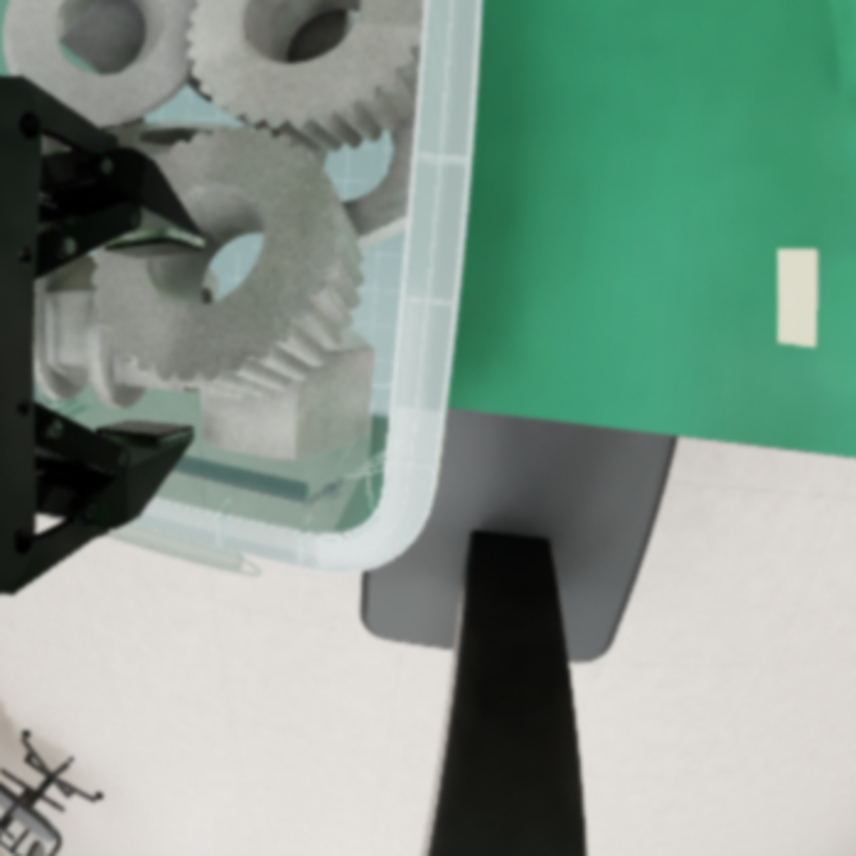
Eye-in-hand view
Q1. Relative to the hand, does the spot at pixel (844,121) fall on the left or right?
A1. Right.

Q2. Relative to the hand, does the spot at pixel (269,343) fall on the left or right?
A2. Right.

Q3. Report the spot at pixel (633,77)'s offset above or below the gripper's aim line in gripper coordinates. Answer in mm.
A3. Up 158 mm.

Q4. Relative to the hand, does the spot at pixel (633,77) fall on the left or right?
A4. Right.

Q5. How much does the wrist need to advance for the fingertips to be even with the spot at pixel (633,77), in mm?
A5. Approx. 118 mm.

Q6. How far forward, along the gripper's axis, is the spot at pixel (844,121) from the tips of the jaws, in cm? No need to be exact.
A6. Approx. 11 cm.

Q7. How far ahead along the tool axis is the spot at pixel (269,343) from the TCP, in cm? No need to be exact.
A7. Approx. 1 cm.

